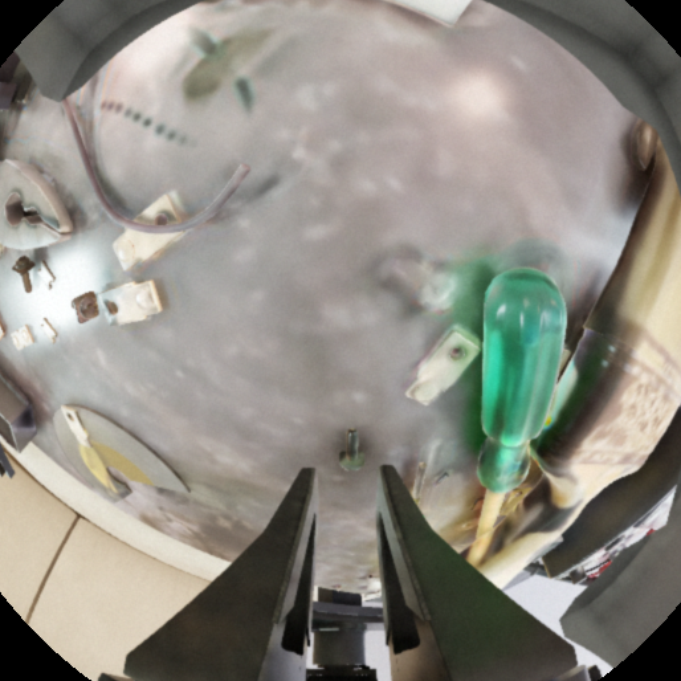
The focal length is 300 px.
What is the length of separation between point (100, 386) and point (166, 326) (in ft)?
0.18

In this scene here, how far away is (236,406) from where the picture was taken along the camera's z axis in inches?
3.87

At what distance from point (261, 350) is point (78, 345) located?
3.27 inches

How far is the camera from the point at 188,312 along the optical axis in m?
0.08

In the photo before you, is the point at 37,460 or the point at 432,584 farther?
the point at 37,460

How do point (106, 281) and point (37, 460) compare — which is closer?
point (106, 281)

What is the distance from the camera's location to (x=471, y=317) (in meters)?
0.08

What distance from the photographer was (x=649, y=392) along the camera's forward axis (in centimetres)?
6.8

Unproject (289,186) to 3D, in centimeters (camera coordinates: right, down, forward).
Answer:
(-1.3, -3.9, 6.7)

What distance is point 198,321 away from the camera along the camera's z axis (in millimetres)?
84

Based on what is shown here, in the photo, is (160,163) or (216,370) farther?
(216,370)

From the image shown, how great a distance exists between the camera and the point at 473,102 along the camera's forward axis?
5.5 centimetres

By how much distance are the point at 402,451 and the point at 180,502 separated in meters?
0.12

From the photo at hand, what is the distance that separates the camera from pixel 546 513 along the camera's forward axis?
99 millimetres

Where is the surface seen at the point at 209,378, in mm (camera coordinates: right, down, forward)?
(-44, 13, 93)

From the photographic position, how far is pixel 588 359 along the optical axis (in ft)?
0.23

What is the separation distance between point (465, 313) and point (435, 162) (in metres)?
0.04

